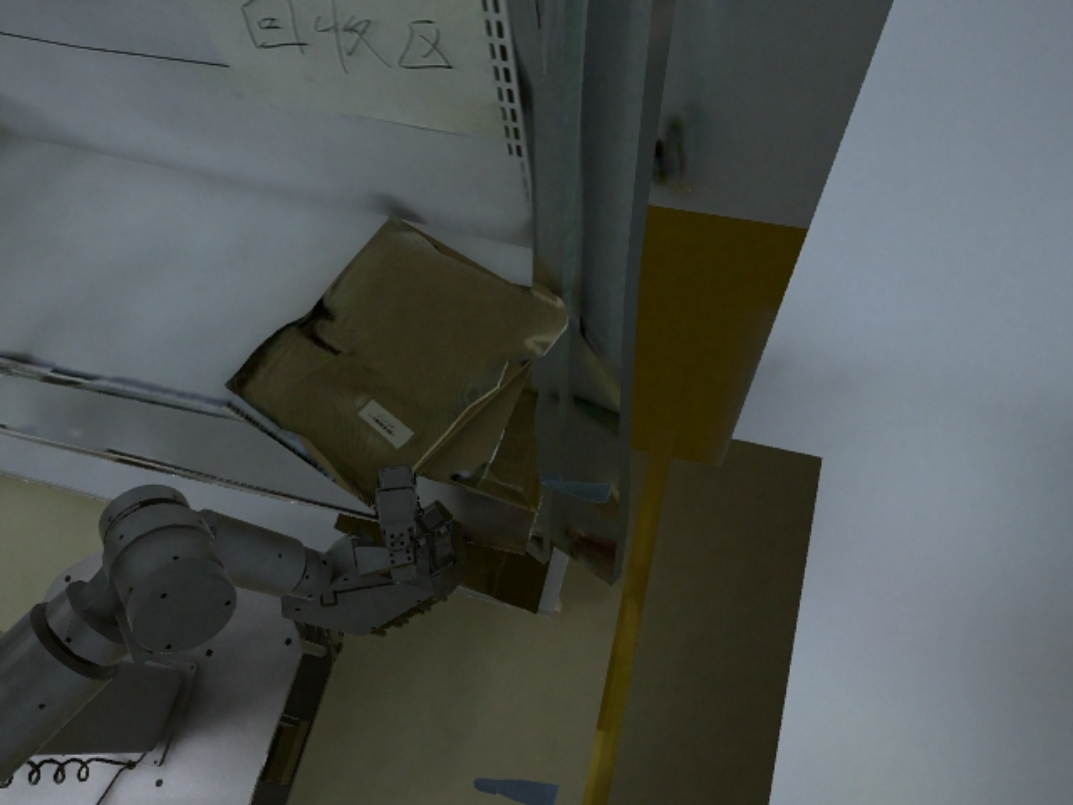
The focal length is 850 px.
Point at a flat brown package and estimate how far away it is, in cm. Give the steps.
Pixel: (347, 394)
Opposite edges: (310, 441), (480, 271)
Span in pixels = √((480 − 310)² + (441 − 271)²) = 240 px
True span ≈ 25.6 cm
Depth = focal length × true span ÷ span in pixels = 850 × 25.6 ÷ 240 = 90.7 cm
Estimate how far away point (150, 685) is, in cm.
139.0
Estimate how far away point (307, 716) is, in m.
1.62
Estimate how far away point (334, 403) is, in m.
0.88
